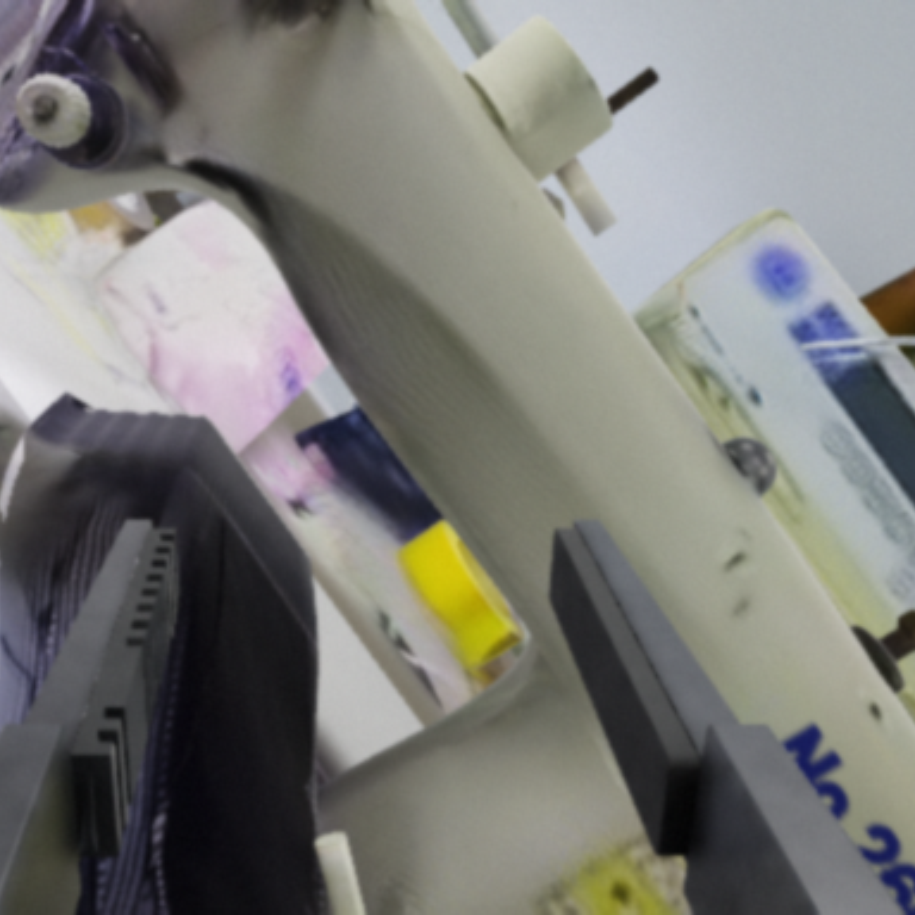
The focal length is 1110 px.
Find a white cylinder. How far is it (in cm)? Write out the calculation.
Pixel: (539, 110)
Endpoints: (500, 43), (581, 151)
Size in the image = √((581 - 500)² + (151 - 43)²) = 135 px
Real size ≈ 4.1 cm
Distance from the camera = focal length · real size / size in the image = 1110 · 4.1 / 135 = 33.7 cm
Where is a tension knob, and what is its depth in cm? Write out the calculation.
Pixel: (58, 106)
Endpoints: (19, 93), (87, 127)
Size in the image = √((87 - 19)² + (127 - 93)²) = 76 px
Real size ≈ 2.0 cm
Distance from the camera = focal length · real size / size in the image = 1110 · 2.0 / 76 = 29.2 cm
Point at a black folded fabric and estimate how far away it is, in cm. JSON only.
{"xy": [239, 761], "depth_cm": 32.5}
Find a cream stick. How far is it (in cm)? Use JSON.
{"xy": [339, 885], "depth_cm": 32.4}
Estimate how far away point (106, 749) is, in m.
0.106
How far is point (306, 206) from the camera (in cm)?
31.9
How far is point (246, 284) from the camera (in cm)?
65.0
